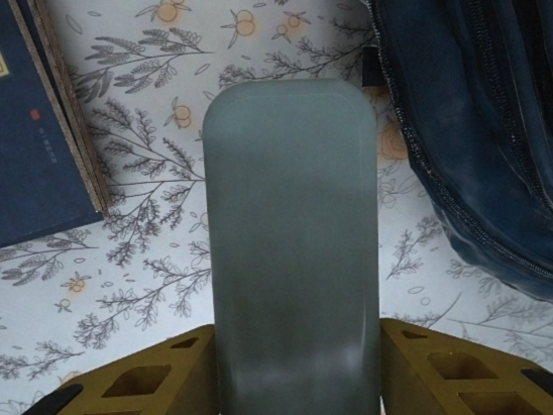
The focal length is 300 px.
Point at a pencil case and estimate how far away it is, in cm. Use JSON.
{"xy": [262, 227], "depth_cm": 7.1}
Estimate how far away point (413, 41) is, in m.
0.14
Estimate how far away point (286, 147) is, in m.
0.07
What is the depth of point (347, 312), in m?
0.07
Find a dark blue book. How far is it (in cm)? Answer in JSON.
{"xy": [25, 1], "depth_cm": 15.6}
